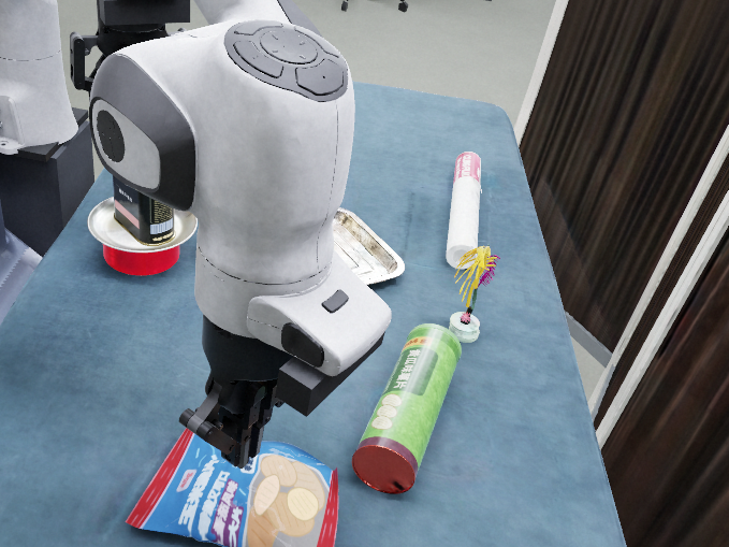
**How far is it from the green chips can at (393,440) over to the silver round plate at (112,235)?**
0.47 m.

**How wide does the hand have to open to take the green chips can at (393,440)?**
0.06 m.

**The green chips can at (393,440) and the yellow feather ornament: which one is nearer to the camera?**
The green chips can.

